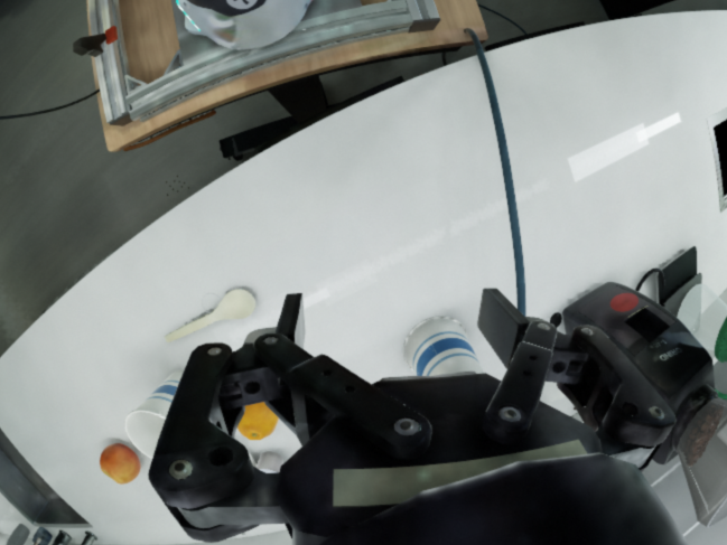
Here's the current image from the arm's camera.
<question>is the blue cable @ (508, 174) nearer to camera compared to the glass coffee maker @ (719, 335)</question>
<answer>yes</answer>
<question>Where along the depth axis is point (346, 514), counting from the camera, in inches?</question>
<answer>2.2 in</answer>
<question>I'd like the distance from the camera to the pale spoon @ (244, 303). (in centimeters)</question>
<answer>39.7 cm</answer>
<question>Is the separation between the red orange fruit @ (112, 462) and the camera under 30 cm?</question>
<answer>no</answer>
